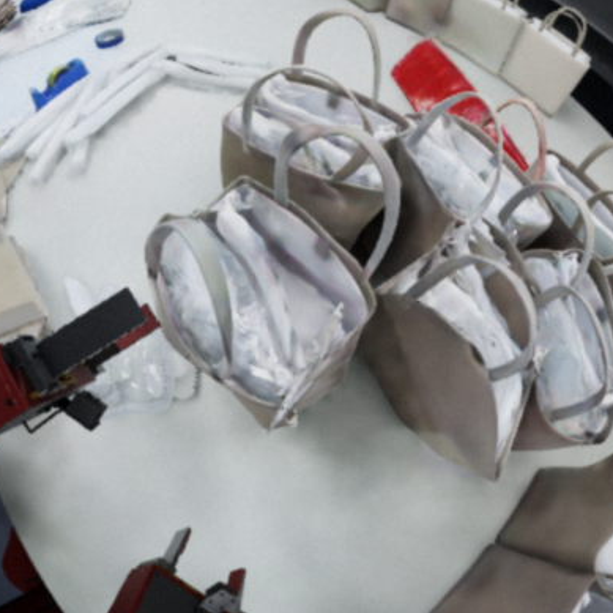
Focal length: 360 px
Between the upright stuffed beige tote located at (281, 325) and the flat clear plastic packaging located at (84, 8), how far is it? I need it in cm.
Approximately 189.8cm.

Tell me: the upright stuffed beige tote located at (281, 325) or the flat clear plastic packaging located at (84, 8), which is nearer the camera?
The upright stuffed beige tote.

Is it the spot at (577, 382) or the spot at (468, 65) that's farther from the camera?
The spot at (468, 65).

